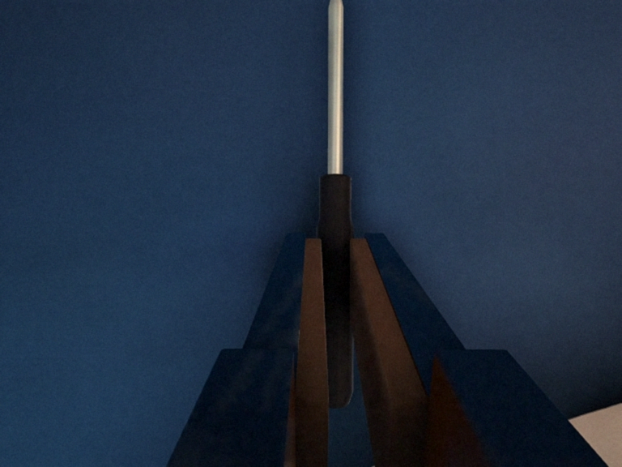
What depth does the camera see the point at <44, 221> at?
Somewhere near 9 centimetres.
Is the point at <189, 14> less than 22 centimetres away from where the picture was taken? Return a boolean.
true
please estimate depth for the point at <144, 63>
Approximately 9 centimetres.
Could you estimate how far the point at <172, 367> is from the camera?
Estimated at 9 centimetres.
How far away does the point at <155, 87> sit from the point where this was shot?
Somewhere near 9 centimetres.
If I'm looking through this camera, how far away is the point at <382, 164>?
That's 9 centimetres.
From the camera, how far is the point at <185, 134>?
It's roughly 9 centimetres from the lens.
